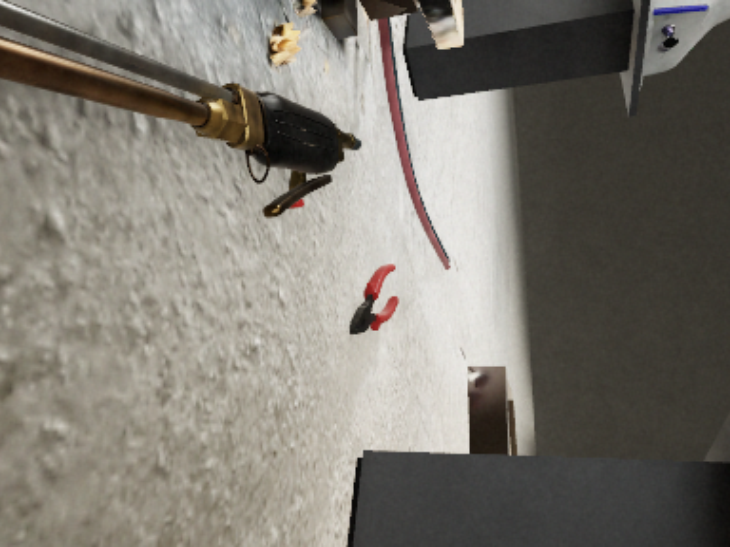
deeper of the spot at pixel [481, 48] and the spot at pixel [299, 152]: the spot at pixel [481, 48]
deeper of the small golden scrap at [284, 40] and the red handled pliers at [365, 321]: the red handled pliers
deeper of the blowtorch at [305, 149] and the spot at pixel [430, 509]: the spot at pixel [430, 509]
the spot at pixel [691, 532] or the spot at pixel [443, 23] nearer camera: the spot at pixel [691, 532]
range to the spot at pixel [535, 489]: 601 millimeters
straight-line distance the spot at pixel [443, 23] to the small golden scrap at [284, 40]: 254 millimeters
